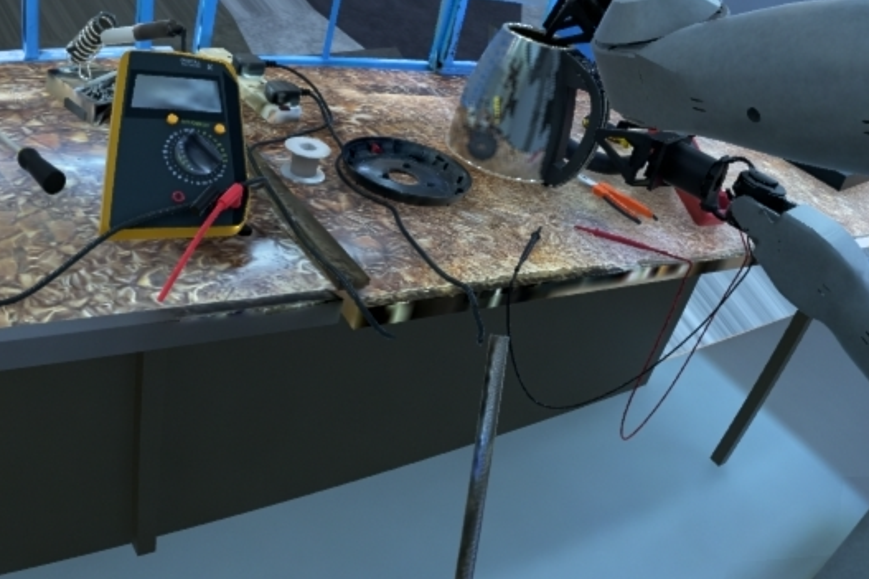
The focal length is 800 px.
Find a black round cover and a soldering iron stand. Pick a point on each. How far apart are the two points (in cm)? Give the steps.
Black round cover: pixel (373, 154), depth ≈ 103.7 cm
Soldering iron stand: pixel (79, 88), depth ≈ 95.2 cm
Offset in the image plane ≈ 38.6 cm
Depth offset = 103.7 - 95.2 = 8.5 cm
Straight-line distance = √(offset in the image plane² + depth offset²) = √(38.6² + 8.5²) = 39.5 cm
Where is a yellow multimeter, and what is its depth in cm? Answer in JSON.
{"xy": [178, 109], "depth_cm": 73.9}
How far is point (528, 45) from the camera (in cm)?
98.4
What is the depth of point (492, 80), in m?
1.01
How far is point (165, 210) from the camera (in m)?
0.68
